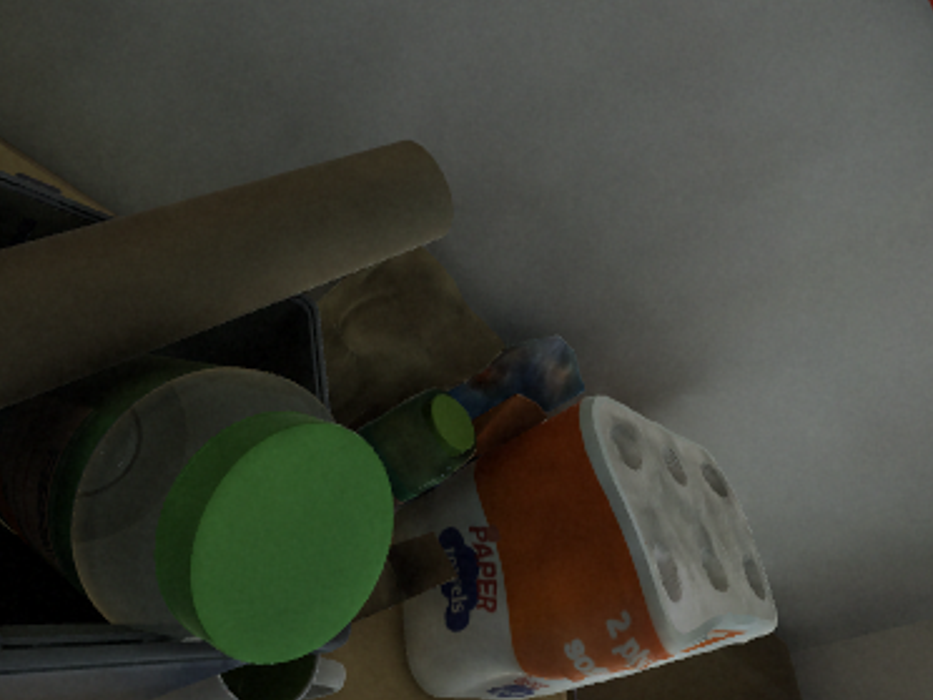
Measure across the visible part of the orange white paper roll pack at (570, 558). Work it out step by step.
Physical size ≈ 23.3 cm
Edges: (533, 426), (604, 679)
Size in pixels = √((604 - 533)² + (679 - 426)²) = 263 px
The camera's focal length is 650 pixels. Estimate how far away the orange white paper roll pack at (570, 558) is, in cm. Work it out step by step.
Depth = focal length × physical size / size in pixels = 650 × 23.3 / 263 = 57.6 cm
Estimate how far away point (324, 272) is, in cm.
24.1
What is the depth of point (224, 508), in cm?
14.9
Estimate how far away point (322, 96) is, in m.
0.591
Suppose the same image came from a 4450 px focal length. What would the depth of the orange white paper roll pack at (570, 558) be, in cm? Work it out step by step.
Depth = focal length × physical size / size in pixels = 4450 × 23.3 / 263 = 394.2 cm
